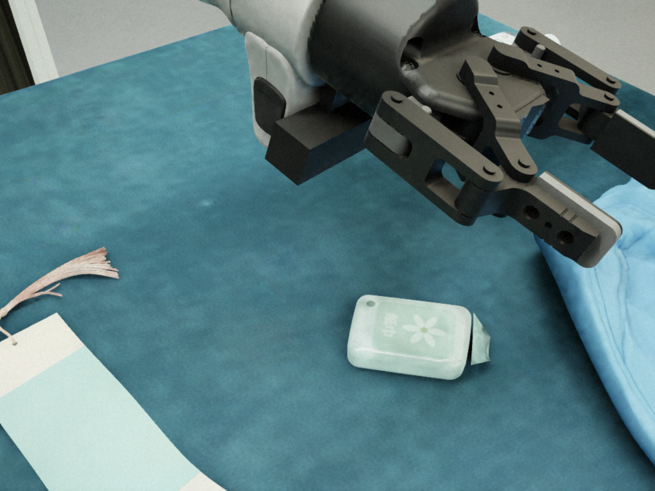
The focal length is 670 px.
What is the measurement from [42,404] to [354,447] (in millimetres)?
192

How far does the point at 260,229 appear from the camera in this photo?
0.531 meters

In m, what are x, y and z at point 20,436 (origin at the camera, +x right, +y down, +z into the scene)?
(-0.181, 0.113, 0.394)

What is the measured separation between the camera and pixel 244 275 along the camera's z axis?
1.621ft

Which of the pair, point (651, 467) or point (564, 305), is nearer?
point (651, 467)

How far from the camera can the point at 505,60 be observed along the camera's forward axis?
0.306 meters

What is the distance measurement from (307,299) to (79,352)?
157 mm

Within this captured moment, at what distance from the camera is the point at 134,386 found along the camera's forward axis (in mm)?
422

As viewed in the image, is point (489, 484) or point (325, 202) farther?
point (325, 202)

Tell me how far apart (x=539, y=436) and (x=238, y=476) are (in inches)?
7.01

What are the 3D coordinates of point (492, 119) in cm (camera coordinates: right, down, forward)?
(6.7, -5.1, 27.0)

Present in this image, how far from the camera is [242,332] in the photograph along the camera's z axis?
454 millimetres

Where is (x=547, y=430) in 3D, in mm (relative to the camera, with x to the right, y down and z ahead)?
(132, 111, 400)

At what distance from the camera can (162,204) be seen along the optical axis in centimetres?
55.4

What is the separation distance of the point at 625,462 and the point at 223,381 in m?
0.244

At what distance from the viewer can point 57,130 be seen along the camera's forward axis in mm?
633

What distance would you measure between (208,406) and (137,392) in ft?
0.155

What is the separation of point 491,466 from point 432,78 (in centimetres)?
22.6

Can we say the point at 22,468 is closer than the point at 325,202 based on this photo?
Yes

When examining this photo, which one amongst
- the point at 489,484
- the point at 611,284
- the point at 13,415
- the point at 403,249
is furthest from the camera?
the point at 403,249

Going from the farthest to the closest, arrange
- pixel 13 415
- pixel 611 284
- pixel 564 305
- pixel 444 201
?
pixel 564 305, pixel 611 284, pixel 13 415, pixel 444 201

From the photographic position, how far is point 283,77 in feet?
1.105

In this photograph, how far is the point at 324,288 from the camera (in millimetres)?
484
